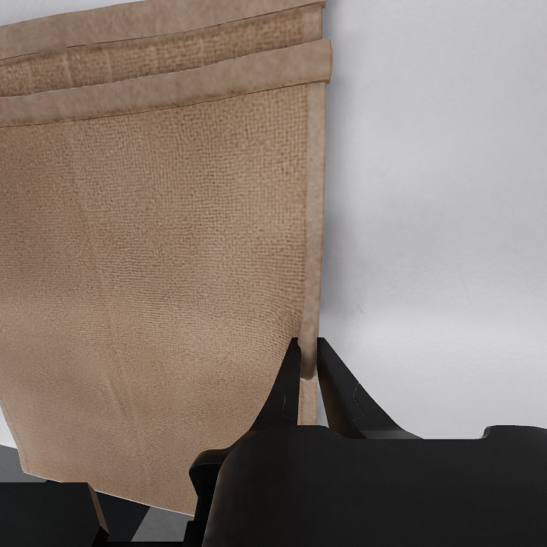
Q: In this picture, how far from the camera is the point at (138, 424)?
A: 23.9 centimeters
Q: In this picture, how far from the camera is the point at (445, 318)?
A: 15.8 centimeters
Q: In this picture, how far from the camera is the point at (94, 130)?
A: 15.4 centimeters
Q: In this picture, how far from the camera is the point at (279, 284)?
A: 15.0 centimeters
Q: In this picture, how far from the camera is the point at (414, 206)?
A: 14.2 centimeters
